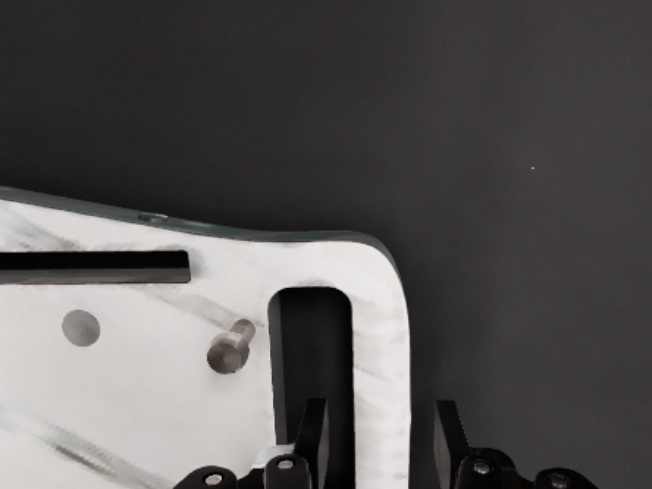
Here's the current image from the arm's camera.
Q: How far sideways must you move the gripper to be aligned with the spot at (466, 385)? Reply in plain English.
A: The sideways correction needed to align the end effector with the spot at (466, 385) is 34 mm to the right.
Q: Which way, up or down in the wrist camera picture, should the jaws move so they point straight at the spot at (150, 90)? Reply in plain English.
A: In the gripper's camera frame, the direction toward the spot at (150, 90) is up.
Q: In the wrist image, what vertical offset does the spot at (466, 385) have from the end effector's pointing axis? Reply in plain English.
A: The TCP, moving up or down in the tool frame to center on the spot at (466, 385), needs to go 6 mm up.
Q: left/right distance from the fingertips to the spot at (150, 90)
Reply in plain English.
A: I need to move sideways to line up with the spot at (150, 90), and the move is 80 mm to the left.
Q: how far do the fingers have to go forward to get to the spot at (466, 385)
Reply in plain English.
A: Looking down the gripper's axis, the fingertips are behind the spot at (466, 385) by 16 mm.
